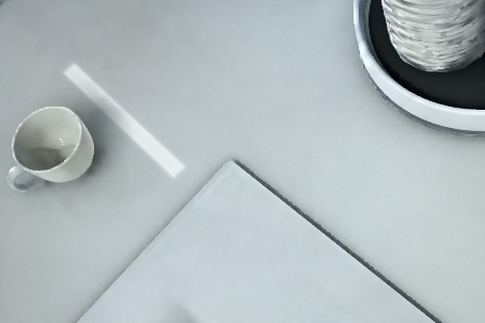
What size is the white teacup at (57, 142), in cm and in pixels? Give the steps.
Actual size ≈ 6.5 cm
Endpoints: (12, 154), (90, 135)
Size in the image = sqrt((90 - 12)^2 + (154 - 135)^2) = 80 px
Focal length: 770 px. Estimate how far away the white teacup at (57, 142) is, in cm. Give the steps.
Depth = focal length * actual size / size in the image = 770 * 6.5 / 80 = 62.6 cm
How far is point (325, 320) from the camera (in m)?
0.59
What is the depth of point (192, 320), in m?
0.61
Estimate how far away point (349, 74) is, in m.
0.68
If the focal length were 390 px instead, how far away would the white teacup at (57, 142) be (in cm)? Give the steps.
Depth = focal length * actual size / size in the image = 390 * 6.5 / 80 = 31.7 cm
